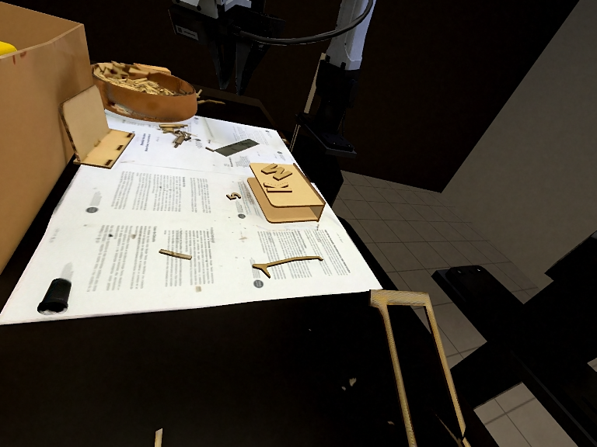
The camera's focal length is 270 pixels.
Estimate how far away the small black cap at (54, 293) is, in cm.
17.2
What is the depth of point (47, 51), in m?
0.232
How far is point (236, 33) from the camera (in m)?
0.280
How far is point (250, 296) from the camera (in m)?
0.225
